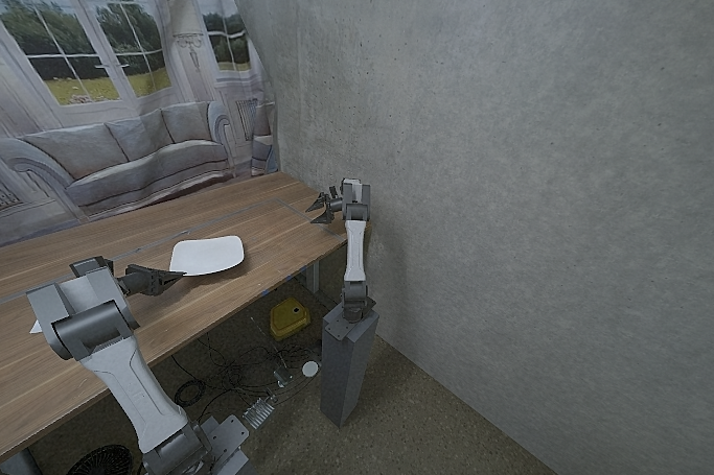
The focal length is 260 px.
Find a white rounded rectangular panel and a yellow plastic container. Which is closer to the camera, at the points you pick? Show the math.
White rounded rectangular panel: pixel (192, 258), depth ≈ 90.6 cm
Yellow plastic container: pixel (297, 317), depth ≈ 172.8 cm
Compare the depths: 90.6 < 172.8
Answer: white rounded rectangular panel
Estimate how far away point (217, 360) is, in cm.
150.6
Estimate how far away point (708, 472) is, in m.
0.929
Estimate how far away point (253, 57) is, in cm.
119.2
